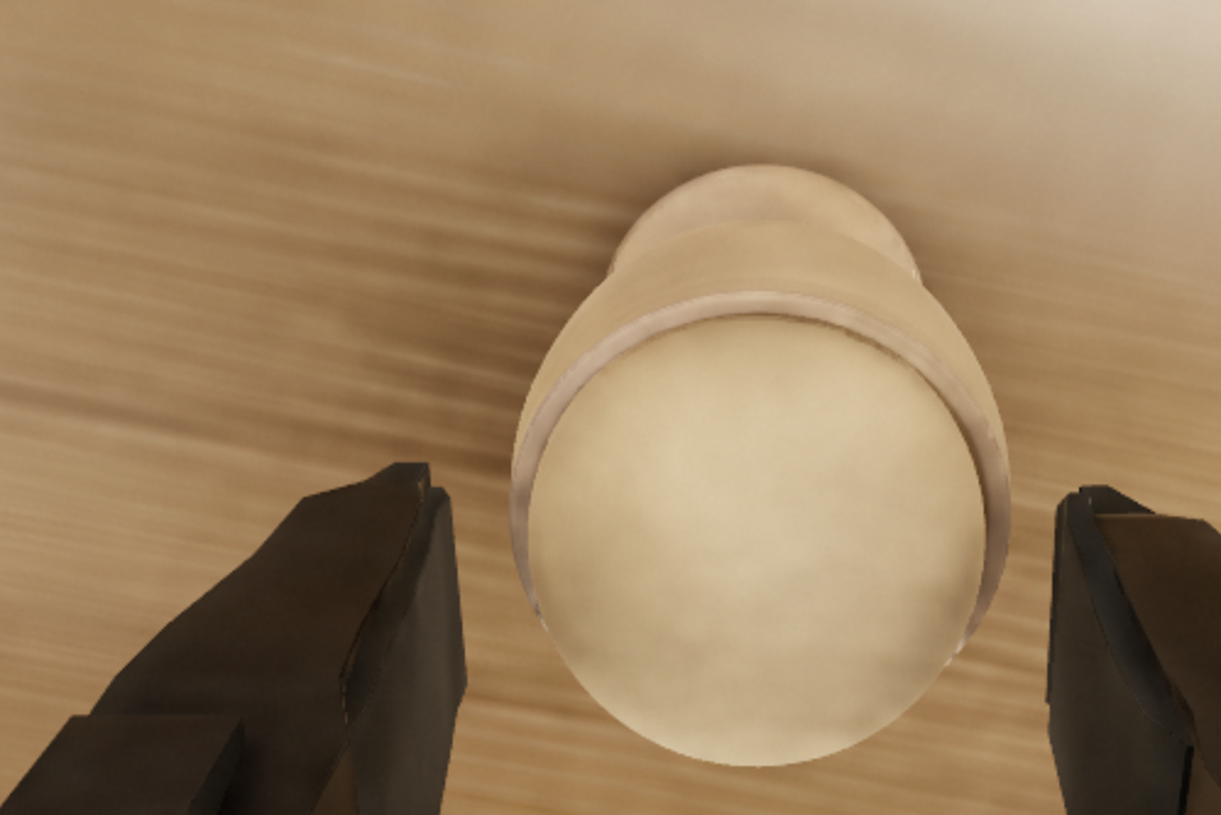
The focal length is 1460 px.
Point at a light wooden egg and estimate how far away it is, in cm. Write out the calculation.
Location: (701, 564)
Opposite edges: (528, 539), (986, 539)
Span in pixels = 986 − 528 = 458 px
True span ≈ 3.9 cm
Depth = focal length × true span / span in pixels = 1460 × 3.9 / 458 = 12.4 cm
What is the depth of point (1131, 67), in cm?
17.5
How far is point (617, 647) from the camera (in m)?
0.119
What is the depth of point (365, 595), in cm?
10.4
